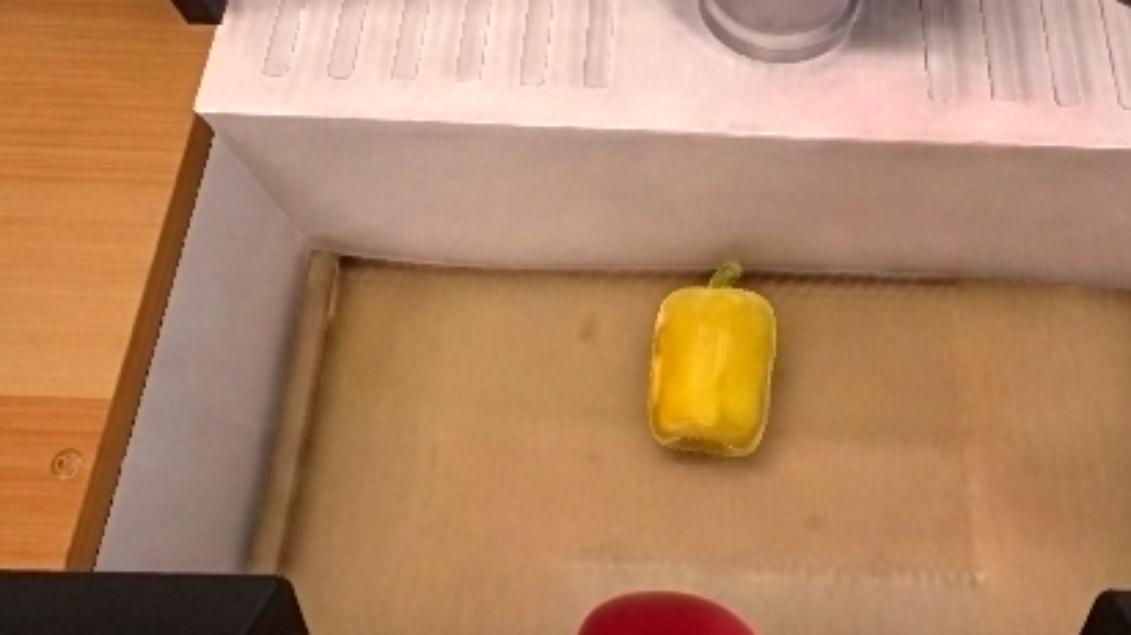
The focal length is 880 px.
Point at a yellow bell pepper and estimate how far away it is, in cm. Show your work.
Position in the image: (714, 322)
Opposite edges: (702, 450), (723, 266)
Span in pixels = sqrt((723 - 702)^2 + (450 - 266)^2) = 185 px
Actual span: about 6.5 cm
Distance from the camera = focal length * actual span / span in pixels = 880 * 6.5 / 185 = 30.9 cm
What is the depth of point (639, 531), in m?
0.306
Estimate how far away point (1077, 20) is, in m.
0.270
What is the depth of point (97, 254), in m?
0.233
